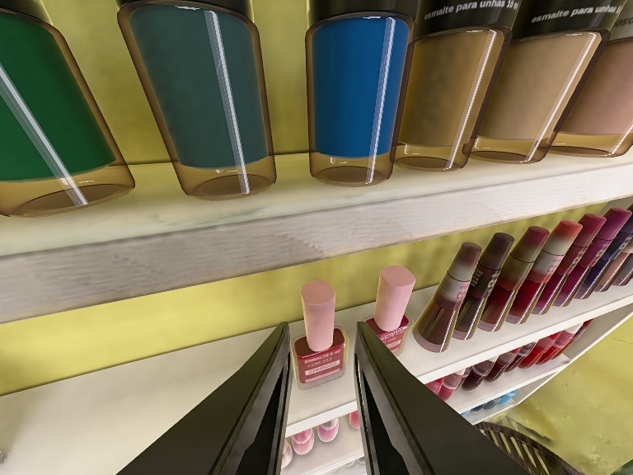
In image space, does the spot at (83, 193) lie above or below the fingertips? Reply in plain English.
In the image, the spot at (83, 193) is above the fingertips.
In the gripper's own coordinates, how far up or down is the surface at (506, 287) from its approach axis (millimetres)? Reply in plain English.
The up/down offset of the surface at (506, 287) from the tool axis, in the end effector's frame, is 16 mm down.
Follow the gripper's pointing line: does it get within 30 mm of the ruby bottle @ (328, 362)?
Nope
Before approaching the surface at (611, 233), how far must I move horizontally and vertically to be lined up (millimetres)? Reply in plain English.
To point right at the surface at (611, 233), I need to shift 217 mm right and 20 mm up.
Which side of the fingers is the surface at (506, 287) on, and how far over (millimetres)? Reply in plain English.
The side-to-side move that centers the gripper on the surface at (506, 287) is 137 mm right.
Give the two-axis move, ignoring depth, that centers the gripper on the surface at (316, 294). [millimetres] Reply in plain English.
In the plane normal to the approach direction, the tool must move to align with the surface at (316, 294) by 2 mm left and 8 mm up.
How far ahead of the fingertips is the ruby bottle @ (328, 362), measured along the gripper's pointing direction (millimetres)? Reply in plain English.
In the gripper's forward direction, the gap from the tips to the ruby bottle @ (328, 362) measures 23 mm.
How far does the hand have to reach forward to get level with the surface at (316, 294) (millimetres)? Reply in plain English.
Looking down the gripper's axis, the fingertips are behind the surface at (316, 294) by 18 mm.
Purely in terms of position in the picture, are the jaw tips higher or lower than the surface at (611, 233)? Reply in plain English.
The jaw tips are lower in the picture.
